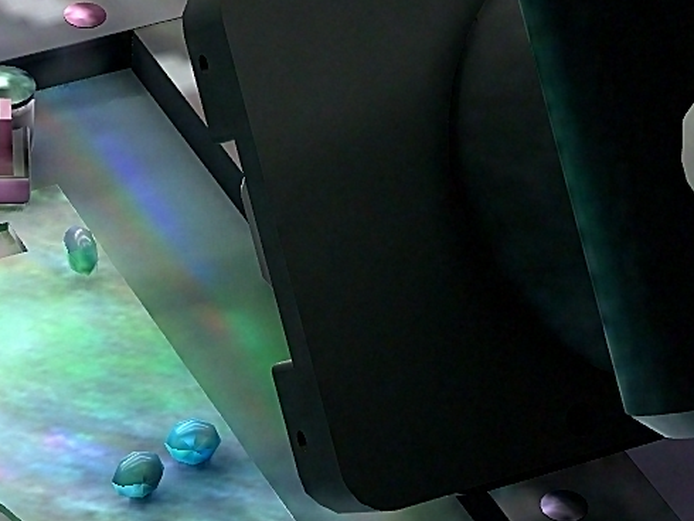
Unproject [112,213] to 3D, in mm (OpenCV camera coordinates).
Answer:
(-33, -7, 648)

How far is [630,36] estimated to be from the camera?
42.9 cm

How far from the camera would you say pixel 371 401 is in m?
0.533

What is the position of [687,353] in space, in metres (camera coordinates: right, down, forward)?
(0.032, 0.009, 0.433)

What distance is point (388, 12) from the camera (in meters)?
0.538

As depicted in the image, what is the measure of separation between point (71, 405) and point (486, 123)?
10.4 cm

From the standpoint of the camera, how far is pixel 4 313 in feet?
2.056

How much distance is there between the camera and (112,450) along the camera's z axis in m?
0.606

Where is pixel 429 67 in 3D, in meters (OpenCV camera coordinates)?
(0.010, -0.022, 0.539)

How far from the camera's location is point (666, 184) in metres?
0.430

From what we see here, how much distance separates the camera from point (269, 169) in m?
0.531

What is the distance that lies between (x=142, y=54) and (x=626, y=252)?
0.240 metres

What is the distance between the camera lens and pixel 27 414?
61.1cm

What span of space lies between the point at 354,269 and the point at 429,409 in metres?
0.018

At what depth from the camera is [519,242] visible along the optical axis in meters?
0.529
